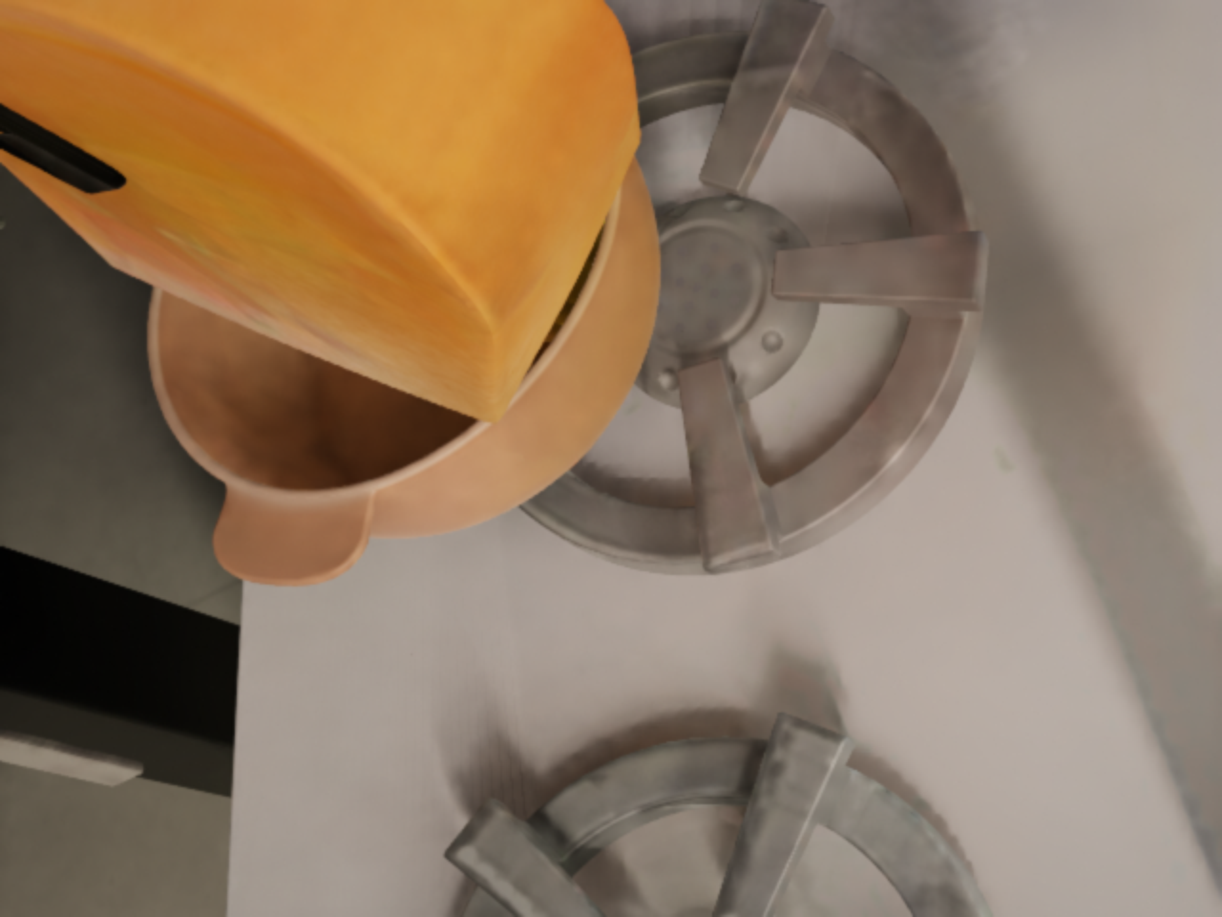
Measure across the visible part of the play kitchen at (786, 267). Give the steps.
Actual span ≈ 12.9 cm
Endpoints: (711, 574), (840, 51)
Span in the image = √((840 − 711)² + (574 − 51)²) = 539 px
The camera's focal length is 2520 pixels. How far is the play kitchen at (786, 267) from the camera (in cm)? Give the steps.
Distance = focal length × actual span / span in the image = 2520 × 12.9 / 539 = 60.3 cm
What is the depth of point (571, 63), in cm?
38.4
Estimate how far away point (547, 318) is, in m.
0.443
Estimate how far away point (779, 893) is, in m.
0.532
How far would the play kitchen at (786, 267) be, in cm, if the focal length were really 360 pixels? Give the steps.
Distance = focal length × actual span / span in the image = 360 × 12.9 / 539 = 8.6 cm
